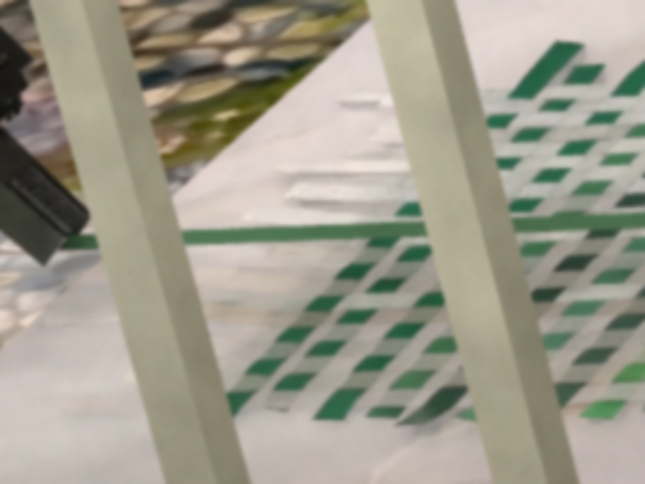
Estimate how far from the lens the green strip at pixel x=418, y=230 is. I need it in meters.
As far as I can tell, the green strip at pixel x=418, y=230 is 3.2 m from the camera.

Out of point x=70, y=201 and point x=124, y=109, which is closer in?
Weighing point x=70, y=201 against point x=124, y=109 for camera distance, the nearer is point x=124, y=109.

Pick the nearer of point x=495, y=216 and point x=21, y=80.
When point x=495, y=216 and point x=21, y=80 are compared by distance to the camera, the closer is point x=495, y=216.

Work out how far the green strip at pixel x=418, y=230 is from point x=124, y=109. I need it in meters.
The Euclidean distance from the green strip at pixel x=418, y=230 to point x=124, y=109 measures 1.1 m.

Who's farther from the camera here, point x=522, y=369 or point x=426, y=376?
Of point x=522, y=369 and point x=426, y=376, the more remote from the camera is point x=426, y=376.

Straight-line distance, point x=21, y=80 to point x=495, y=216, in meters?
Point x=495, y=216 lies at a distance from point x=21, y=80 of about 1.2 m.

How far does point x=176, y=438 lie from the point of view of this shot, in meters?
From the viewpoint of this photo, point x=176, y=438 is 2.1 m away.

